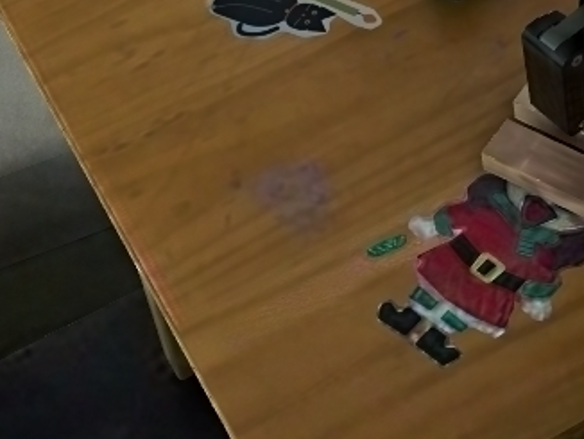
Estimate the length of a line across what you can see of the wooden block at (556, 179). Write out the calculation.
Actual span ≈ 2.8 cm
Edges: (547, 200), (571, 149)
Apparent span = √((571 − 547)² + (200 − 149)²) = 56 px
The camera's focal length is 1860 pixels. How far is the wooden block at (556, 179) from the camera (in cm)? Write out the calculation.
Depth = focal length × actual span / apparent span = 1860 × 2.8 / 56 = 93.0 cm
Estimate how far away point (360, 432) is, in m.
0.861
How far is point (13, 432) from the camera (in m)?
1.498
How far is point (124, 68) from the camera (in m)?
1.013
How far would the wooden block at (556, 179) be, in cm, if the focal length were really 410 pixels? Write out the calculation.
Depth = focal length × actual span / apparent span = 410 × 2.8 / 56 = 20.5 cm
